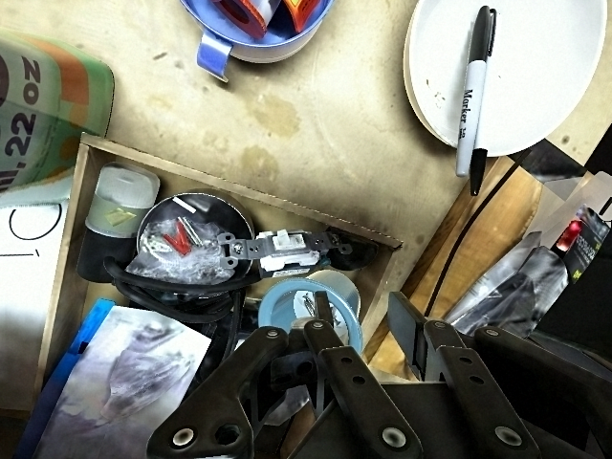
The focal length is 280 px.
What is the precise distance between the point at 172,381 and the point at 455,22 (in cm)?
35.4

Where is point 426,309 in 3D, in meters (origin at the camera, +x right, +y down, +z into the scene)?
(0.118, 0.078, 0.277)

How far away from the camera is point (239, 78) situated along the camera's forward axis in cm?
21.9

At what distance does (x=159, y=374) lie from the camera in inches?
8.41

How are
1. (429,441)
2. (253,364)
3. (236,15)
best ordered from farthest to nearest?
(236,15) → (253,364) → (429,441)

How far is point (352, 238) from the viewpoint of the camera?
0.245 metres

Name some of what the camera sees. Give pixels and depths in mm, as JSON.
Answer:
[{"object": "cylindrical container", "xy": [112, 236], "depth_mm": 198}, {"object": "light switch", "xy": [277, 256], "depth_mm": 211}]

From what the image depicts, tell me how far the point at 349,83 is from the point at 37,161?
21.7cm

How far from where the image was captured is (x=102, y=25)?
7.79 inches

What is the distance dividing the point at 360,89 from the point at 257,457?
38.8 cm

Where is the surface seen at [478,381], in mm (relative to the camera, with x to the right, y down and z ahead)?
(49, 43, 80)

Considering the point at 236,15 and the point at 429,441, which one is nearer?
the point at 429,441

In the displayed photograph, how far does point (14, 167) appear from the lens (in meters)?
0.152

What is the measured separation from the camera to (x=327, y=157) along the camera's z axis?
24.5cm

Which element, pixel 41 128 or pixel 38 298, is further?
pixel 38 298

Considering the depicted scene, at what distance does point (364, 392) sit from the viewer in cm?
7.4

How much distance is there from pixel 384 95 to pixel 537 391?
0.718 feet

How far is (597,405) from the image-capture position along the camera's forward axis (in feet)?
0.255
